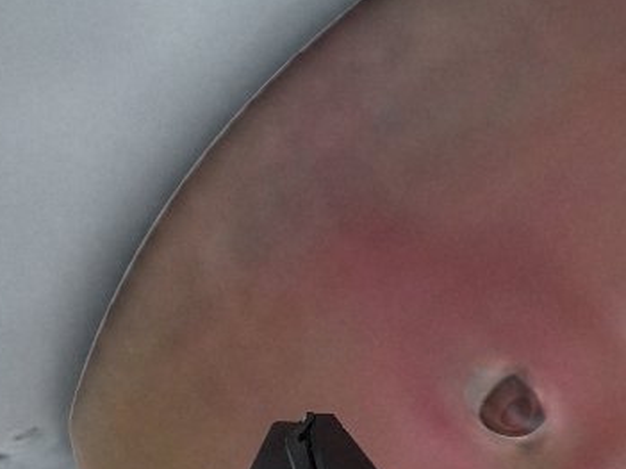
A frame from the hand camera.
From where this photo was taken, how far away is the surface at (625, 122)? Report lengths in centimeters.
18.7 cm

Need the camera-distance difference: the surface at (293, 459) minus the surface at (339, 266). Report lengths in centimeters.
-6.0 cm

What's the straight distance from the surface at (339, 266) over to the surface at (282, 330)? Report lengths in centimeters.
1.5 cm

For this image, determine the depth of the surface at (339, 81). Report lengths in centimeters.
20.3 cm

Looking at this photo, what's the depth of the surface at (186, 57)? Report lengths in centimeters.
20.4 cm

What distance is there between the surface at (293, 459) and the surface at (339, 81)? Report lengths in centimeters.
7.4 cm

